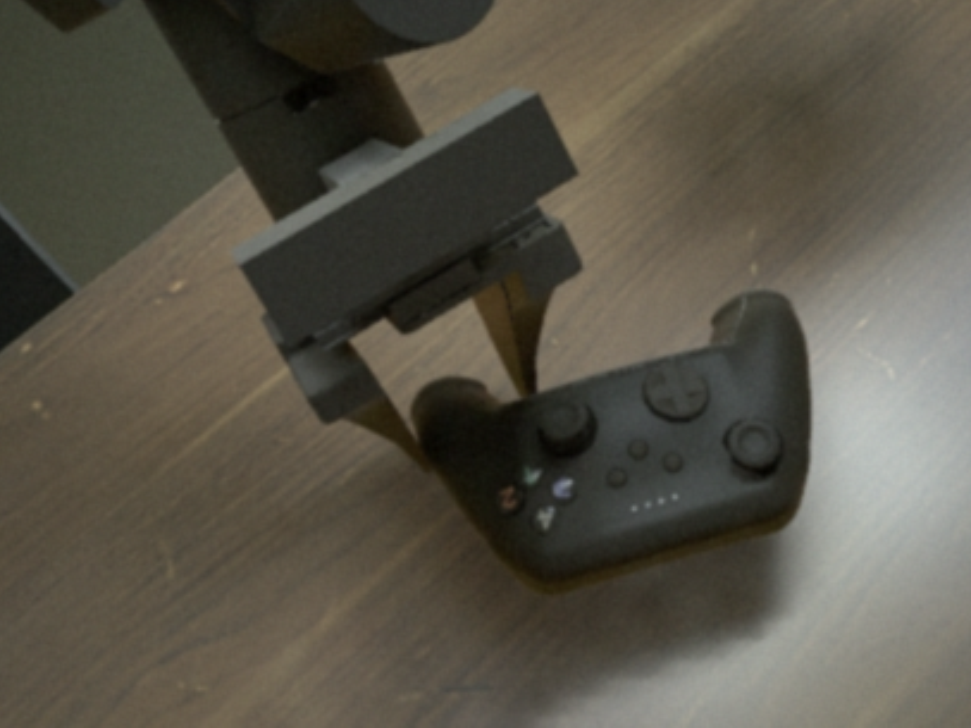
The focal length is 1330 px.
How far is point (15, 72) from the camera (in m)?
1.913
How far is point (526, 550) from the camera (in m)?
0.473
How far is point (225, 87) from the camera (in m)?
0.402
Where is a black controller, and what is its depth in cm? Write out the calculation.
Position in the image: (714, 423)
Opposite edges: (451, 500), (811, 396)
Size in the image = √((811 − 451)² + (500 − 396)²) = 375 px
Actual size ≈ 13.8 cm
Distance from the camera = focal length × actual size / size in the image = 1330 × 13.8 / 375 = 48.9 cm
